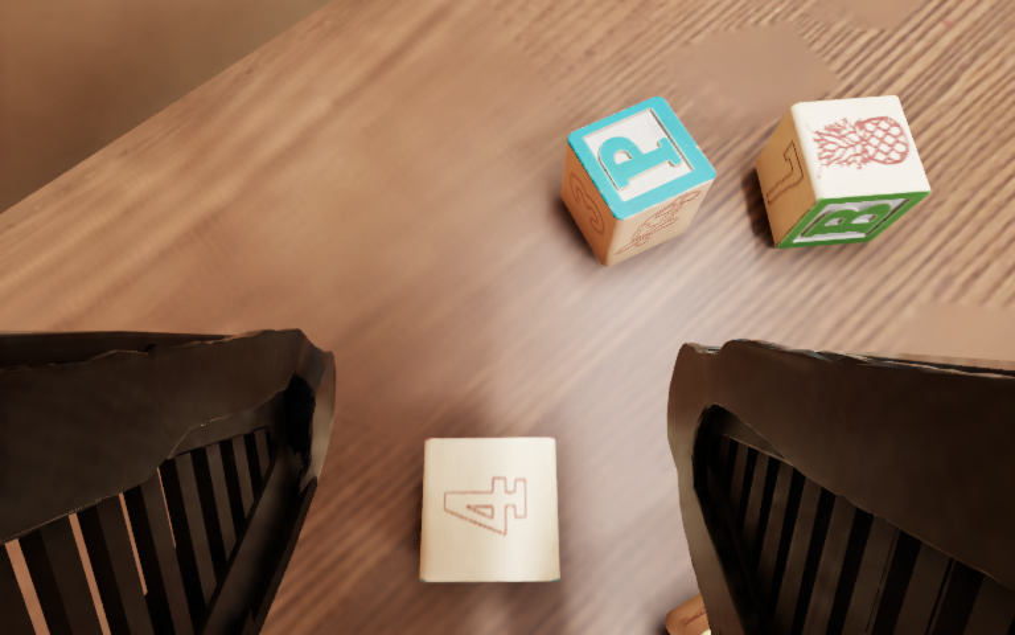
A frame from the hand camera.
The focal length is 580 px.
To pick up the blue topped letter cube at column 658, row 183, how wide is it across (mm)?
42 mm
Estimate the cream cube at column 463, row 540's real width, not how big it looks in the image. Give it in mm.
29 mm
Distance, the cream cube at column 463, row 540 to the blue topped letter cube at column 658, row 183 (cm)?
10.0 cm
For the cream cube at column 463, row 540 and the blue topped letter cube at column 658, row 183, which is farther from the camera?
the blue topped letter cube
